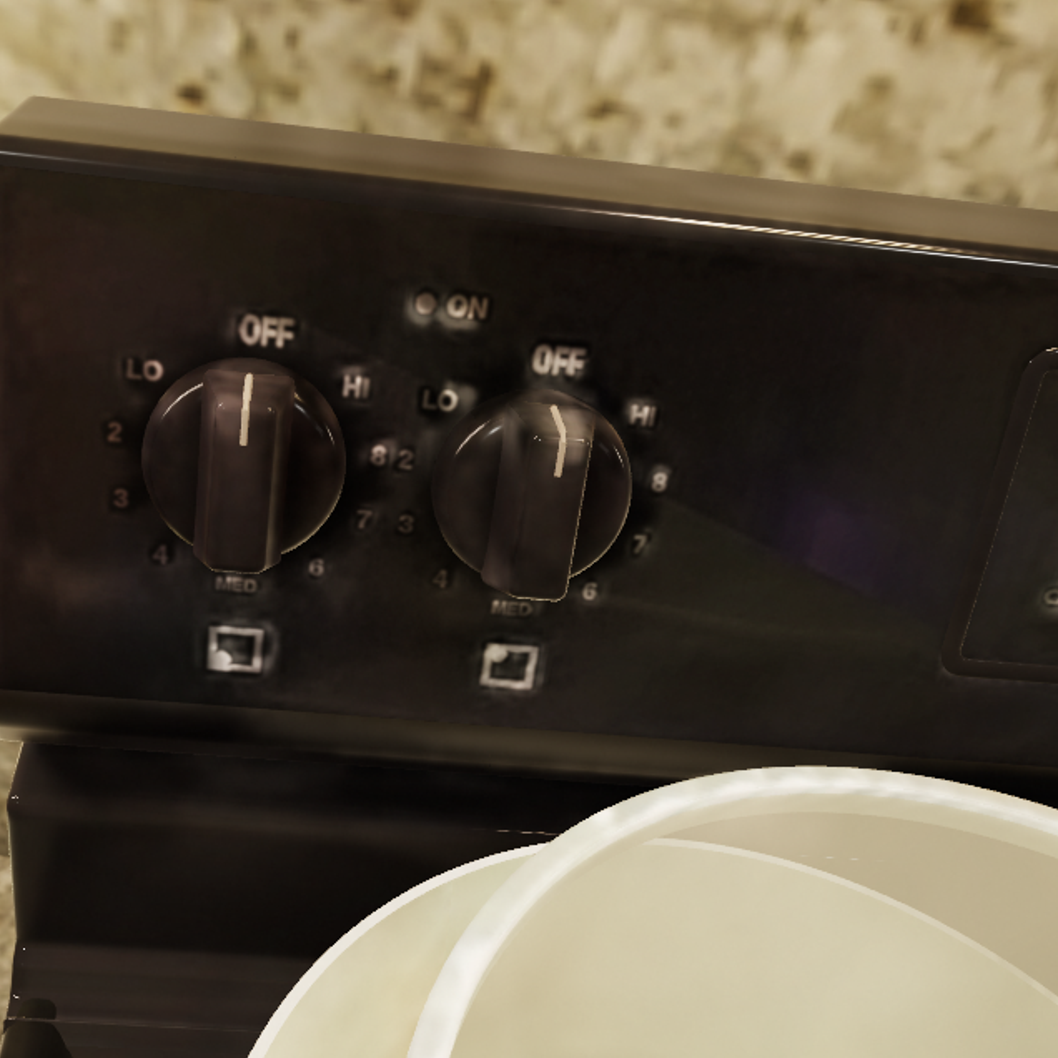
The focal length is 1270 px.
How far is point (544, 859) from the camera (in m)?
0.278
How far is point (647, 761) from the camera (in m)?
0.361
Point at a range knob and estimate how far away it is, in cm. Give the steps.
Position in the image: (511, 484)
Endpoints: (461, 558), (603, 416)
Size in the image = √((603 - 461)² + (558 - 416)²) = 201 px
Real size ≈ 5.0 cm
Distance = focal length × real size / size in the image = 1270 × 5.0 / 201 = 31.6 cm
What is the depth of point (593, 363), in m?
0.315
